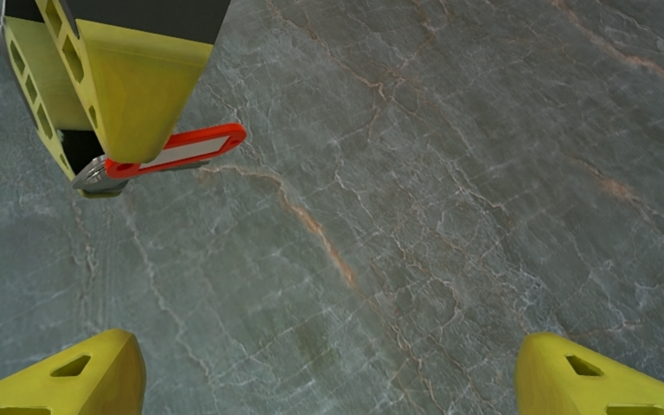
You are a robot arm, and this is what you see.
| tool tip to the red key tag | 4.1 inches. |
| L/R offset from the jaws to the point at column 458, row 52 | Right: 3.3 inches. |
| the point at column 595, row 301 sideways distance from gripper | Right: 5.3 inches. |
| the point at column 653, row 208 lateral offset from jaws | Right: 7.2 inches. |
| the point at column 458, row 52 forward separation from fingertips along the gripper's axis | 11.3 inches. |
